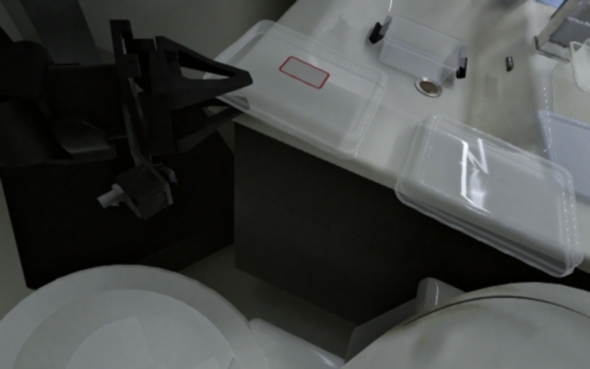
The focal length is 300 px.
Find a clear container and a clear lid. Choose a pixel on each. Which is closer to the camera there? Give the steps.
Clear container: pixel (426, 57), depth ~ 59.6 cm
Clear lid: pixel (343, 104), depth ~ 28.4 cm
Compare the depths: 28.4 < 59.6
Closer to the camera: clear lid
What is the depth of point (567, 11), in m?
0.46
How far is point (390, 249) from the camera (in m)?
0.44
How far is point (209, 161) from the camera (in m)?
0.98
